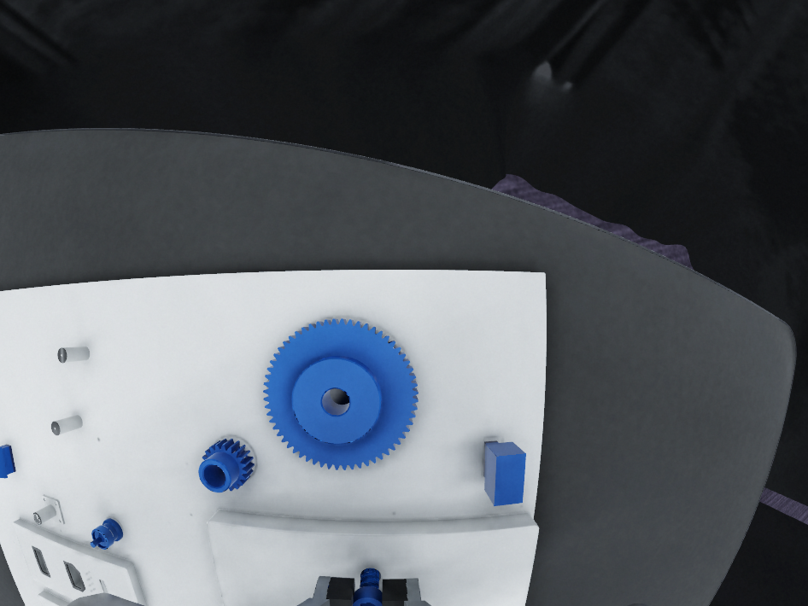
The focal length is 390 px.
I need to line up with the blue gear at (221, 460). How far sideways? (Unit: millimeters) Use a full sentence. In the left-right direction, the blue gear at (221, 460) is displaced from the claw by 60 mm to the left.
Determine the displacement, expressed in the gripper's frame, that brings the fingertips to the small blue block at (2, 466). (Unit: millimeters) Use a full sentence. The fingertips will meet the small blue block at (2, 466) after a gripper-frame move of 242 mm to the left, 19 mm up and 14 mm forward.
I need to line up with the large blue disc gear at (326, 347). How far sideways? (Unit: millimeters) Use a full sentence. In the left-right direction, the large blue disc gear at (326, 347) is displaced from the claw by 16 mm to the left.
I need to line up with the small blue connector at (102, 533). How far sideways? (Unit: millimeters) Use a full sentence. In the left-right direction, the small blue connector at (102, 533) is displaced from the claw by 145 mm to the left.
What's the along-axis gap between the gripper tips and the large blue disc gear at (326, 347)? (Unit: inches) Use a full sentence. The forward distance from the fingertips along the gripper's axis to the large blue disc gear at (326, 347) is 0.6 in.
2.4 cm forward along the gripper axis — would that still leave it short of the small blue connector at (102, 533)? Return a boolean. False
